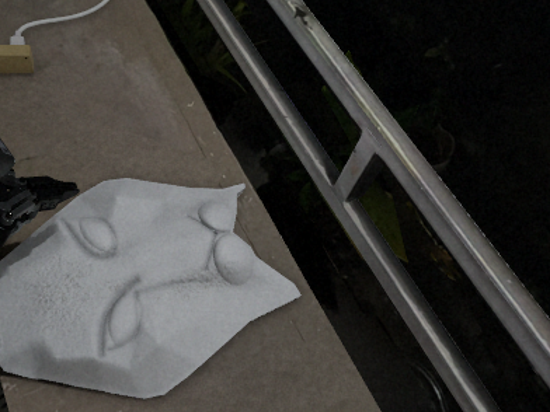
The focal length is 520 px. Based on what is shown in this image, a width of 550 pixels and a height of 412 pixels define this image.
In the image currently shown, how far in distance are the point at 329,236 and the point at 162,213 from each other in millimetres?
815

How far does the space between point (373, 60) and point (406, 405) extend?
3.744 ft

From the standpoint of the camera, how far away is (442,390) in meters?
1.25

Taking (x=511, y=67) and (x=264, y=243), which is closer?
(x=264, y=243)

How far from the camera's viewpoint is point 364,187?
0.59m

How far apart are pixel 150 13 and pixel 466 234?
683 millimetres

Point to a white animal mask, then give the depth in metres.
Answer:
[138, 318], 0.565 metres

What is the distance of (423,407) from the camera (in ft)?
4.01

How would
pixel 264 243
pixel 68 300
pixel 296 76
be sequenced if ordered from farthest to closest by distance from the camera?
pixel 296 76
pixel 264 243
pixel 68 300

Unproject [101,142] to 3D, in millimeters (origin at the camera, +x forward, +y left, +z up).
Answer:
(744, 248, 91)

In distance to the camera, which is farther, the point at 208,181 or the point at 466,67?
the point at 466,67

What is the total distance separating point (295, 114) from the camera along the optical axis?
2.208 feet

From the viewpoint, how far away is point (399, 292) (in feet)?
1.89

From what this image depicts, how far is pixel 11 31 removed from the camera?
0.82 meters

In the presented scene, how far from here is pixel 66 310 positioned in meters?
0.55

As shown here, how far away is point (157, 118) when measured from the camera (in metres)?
0.79

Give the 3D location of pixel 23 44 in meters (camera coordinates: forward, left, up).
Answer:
(0.777, 0.378, 0.243)

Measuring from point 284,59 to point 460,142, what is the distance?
0.63 metres
